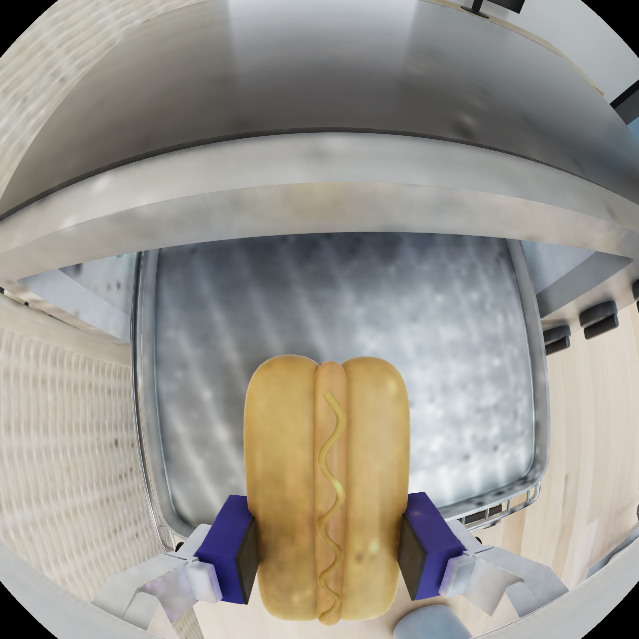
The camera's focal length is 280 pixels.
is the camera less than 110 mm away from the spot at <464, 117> yes
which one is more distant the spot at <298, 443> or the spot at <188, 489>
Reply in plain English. Farther: the spot at <188, 489>
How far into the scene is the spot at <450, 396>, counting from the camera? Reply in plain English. 150 mm.
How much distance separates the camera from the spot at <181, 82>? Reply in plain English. Close to 64 mm.
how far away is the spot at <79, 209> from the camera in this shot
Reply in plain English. 53 mm from the camera.
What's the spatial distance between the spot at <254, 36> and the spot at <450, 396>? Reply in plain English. Estimated: 208 mm.
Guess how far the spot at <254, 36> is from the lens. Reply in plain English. The spot at <254, 36> sits about 75 mm away.
